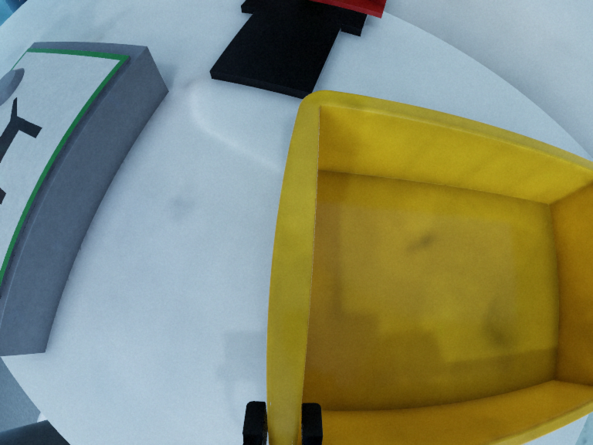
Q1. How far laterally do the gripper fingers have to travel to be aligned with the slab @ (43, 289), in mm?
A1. It's 174 millimetres left.

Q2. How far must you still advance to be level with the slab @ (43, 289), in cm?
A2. 5.0 centimetres forward.

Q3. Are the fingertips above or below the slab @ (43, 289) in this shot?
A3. In the shot, the fingertips are below the slab @ (43, 289).

